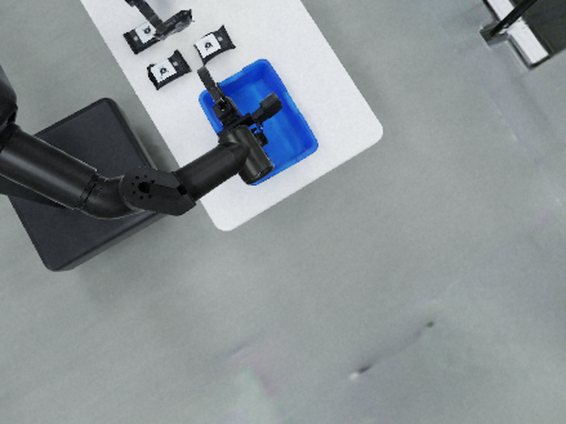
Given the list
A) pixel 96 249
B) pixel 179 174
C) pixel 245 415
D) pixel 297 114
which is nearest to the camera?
pixel 179 174

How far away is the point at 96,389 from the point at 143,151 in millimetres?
1168

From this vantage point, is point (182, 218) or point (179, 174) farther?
point (182, 218)

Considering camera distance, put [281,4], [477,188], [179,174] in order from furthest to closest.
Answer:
[477,188] → [281,4] → [179,174]

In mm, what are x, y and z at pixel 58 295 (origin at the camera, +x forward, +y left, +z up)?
(1864, 1102, -410)

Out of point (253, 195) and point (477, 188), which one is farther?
point (477, 188)

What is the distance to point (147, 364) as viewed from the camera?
1860 millimetres

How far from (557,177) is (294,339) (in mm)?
1538

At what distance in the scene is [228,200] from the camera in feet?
3.903

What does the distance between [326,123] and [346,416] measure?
142.7 cm

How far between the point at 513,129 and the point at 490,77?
28.8 cm

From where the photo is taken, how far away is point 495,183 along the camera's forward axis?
2.022m

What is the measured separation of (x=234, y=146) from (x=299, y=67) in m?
0.535

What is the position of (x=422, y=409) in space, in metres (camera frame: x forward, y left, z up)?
(1.909, -0.661, -0.942)

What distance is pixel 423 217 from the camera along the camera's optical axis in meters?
1.989

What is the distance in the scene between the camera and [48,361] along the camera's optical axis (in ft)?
6.023

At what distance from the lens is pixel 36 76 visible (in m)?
1.950

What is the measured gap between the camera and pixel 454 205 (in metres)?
2.002

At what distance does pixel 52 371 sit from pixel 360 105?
184.6cm

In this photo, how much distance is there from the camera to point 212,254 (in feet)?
6.299

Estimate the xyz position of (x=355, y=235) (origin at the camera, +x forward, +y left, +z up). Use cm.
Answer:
(196.4, -35.3, -11.4)

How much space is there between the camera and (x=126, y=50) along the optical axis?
47.81 inches

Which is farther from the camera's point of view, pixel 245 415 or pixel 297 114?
pixel 245 415
